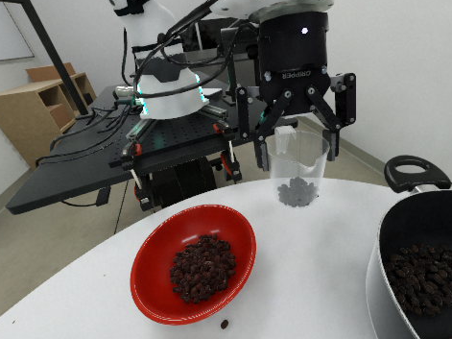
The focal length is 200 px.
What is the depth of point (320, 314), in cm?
24.4
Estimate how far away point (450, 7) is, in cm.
91.8
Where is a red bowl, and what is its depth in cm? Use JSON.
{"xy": [145, 280], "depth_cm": 26.1}
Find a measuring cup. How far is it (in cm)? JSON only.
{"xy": [292, 186], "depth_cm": 25.2}
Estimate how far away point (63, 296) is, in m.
0.292
